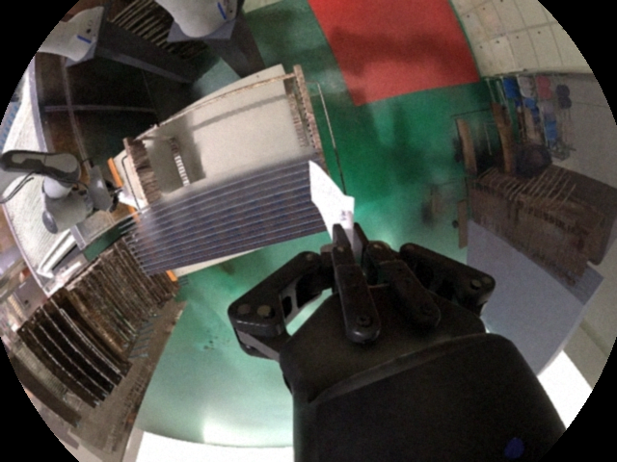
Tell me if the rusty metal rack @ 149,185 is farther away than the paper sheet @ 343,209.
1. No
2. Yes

2

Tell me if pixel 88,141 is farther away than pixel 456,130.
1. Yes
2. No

2

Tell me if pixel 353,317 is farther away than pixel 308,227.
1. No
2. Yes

1

